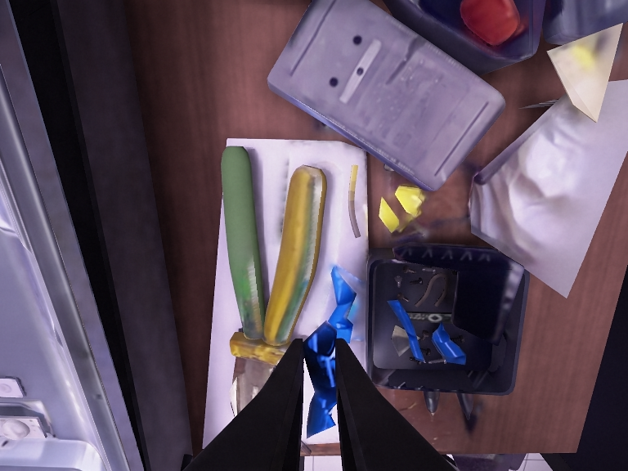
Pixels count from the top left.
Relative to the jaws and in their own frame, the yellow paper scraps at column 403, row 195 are 6 cm to the right, 3 cm up and 11 cm forward.
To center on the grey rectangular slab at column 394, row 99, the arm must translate right.
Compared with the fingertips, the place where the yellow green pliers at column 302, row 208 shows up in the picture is higher.
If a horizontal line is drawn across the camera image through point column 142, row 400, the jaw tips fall above it.
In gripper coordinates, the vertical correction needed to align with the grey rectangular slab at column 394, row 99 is 9 cm up.
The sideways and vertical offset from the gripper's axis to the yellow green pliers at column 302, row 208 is 1 cm to the left and 3 cm up.
